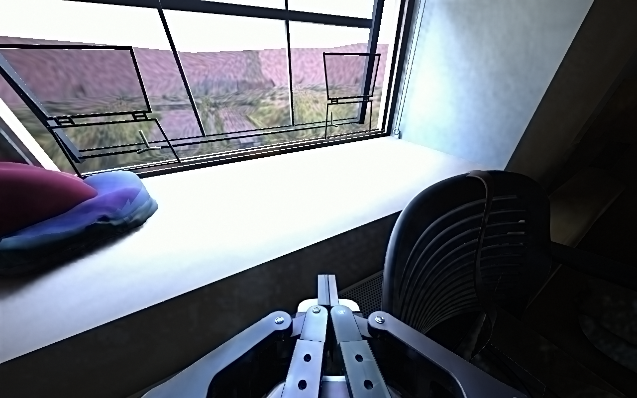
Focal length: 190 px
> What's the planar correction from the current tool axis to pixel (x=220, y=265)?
Aligning the claw with pixel (x=220, y=265) in the gripper's frame takes 0.166m to the left and 0.058m down.
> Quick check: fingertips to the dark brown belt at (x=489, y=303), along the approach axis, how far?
It's 0.168m.
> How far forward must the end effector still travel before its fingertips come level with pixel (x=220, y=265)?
Around 0.159m to go.
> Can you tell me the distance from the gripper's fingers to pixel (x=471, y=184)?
roughly 0.337m
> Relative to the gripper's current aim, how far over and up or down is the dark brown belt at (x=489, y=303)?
Correction is 0.288m to the right and 0.131m down.
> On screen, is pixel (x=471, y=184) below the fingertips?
No.
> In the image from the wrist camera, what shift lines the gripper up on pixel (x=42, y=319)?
The move is 0.361m to the left and 0.097m down.
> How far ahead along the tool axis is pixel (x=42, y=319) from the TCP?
Pixel (x=42, y=319) is 0.089m ahead.
